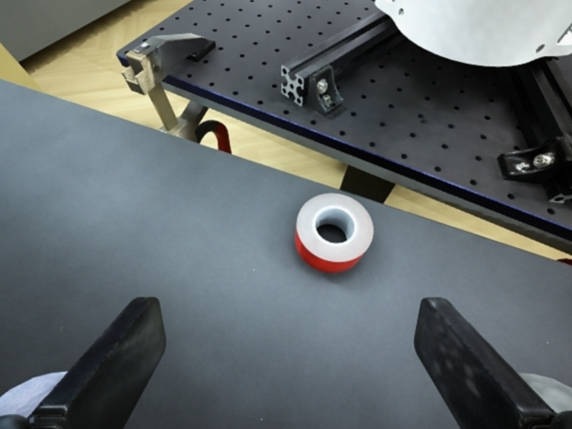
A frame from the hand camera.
the red tape roll at pixel <305, 236> camera distance:
17.0 cm.
the point at <562, 106> distance from lens:
23.2 cm.
estimated depth of the point at <286, 146>:
121.8 cm.
estimated depth of the point at <412, 163>:
22.9 cm.
depth reading for the point at <515, 160>:
22.7 cm.
distance camera to the point at <245, 278>:
18.2 cm.
depth reading for the point at <435, 383>:
7.6 cm.
